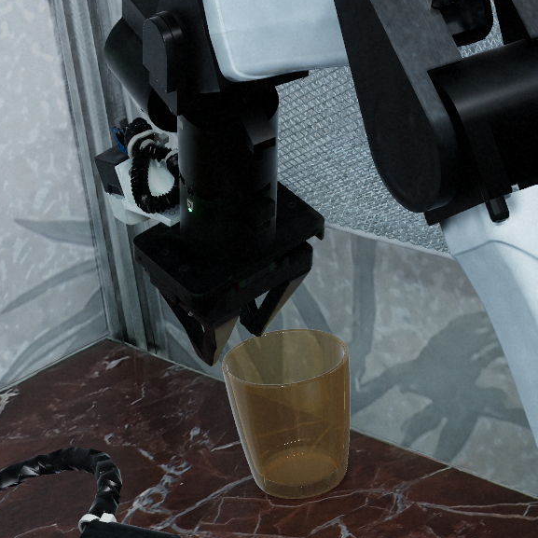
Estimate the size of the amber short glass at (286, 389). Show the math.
Real size: about 11.5 cm
Edges: (284, 329), (291, 498)
Size in pixels = sqrt((291 - 284)^2 + (498 - 329)^2) = 169 px
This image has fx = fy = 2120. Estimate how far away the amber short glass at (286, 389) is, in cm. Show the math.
Depth = focal length * real size / size in pixels = 2120 * 11.5 / 169 = 144.3 cm
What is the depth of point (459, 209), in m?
0.945
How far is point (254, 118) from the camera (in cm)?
118.3
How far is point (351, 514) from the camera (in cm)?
138.2
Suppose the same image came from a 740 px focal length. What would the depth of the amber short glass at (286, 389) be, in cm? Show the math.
Depth = focal length * real size / size in pixels = 740 * 11.5 / 169 = 50.4 cm
